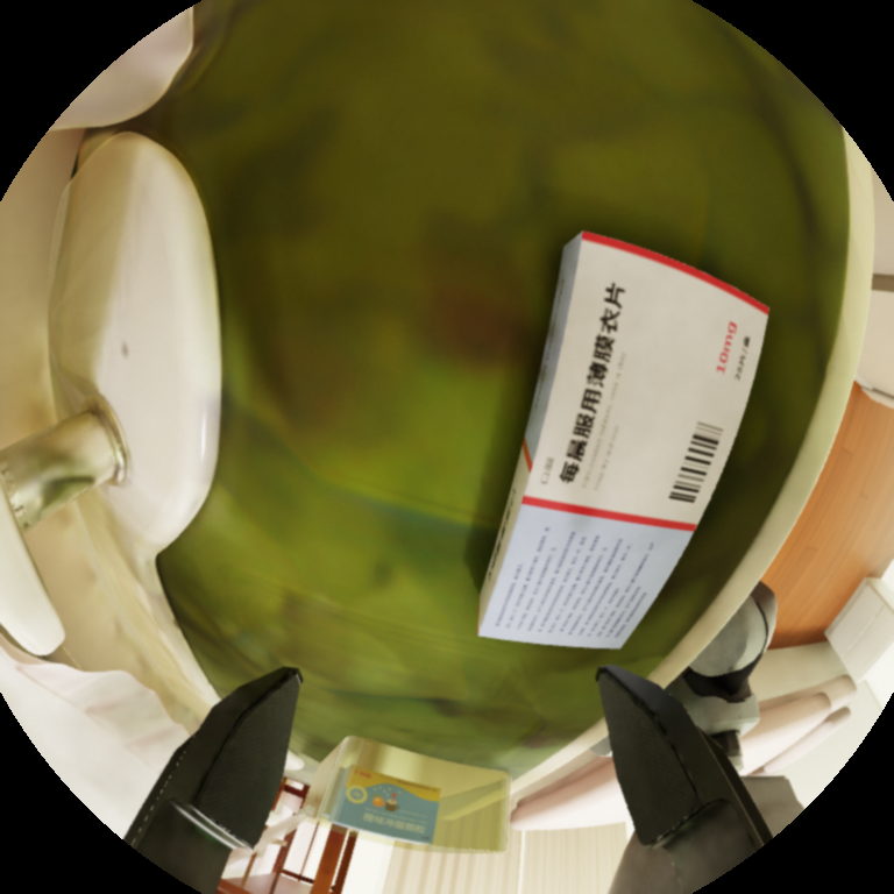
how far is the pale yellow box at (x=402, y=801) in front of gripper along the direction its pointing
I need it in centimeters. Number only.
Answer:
5.3
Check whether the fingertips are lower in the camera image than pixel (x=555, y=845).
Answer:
No.
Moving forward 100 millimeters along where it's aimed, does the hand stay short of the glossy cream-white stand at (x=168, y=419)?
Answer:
No.
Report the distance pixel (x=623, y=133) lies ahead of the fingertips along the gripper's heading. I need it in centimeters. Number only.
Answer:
2.3
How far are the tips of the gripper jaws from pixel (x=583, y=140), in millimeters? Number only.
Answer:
163
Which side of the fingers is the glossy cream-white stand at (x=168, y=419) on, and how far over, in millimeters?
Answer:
118 left
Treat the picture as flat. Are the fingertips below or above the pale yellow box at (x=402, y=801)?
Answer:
Above.
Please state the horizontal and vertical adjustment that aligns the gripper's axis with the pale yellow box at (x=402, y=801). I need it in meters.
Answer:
0.036 left, 0.238 down
